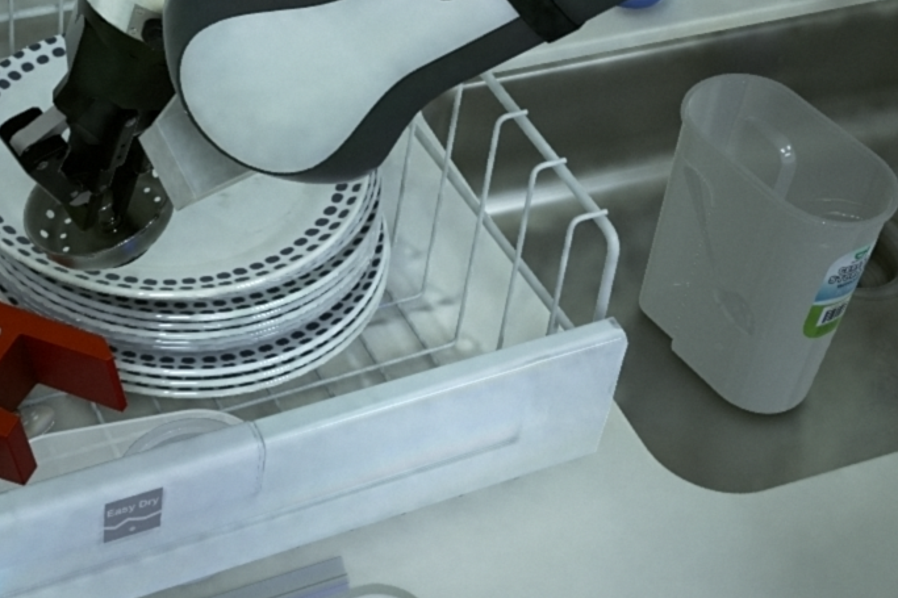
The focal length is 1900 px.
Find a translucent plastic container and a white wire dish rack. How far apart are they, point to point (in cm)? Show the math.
Translucent plastic container: at (773, 297), depth ≈ 130.3 cm
White wire dish rack: at (531, 393), depth ≈ 101.9 cm
Difference across the image ≈ 19.9 cm
Depth difference = 130.3 - 101.9 = 28.4 cm
Straight-line distance = √(difference across the image² + depth difference²) = √(19.9² + 28.4²) = 34.7 cm
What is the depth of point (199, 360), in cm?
112.2
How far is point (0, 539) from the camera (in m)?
0.906
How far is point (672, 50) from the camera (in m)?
1.492
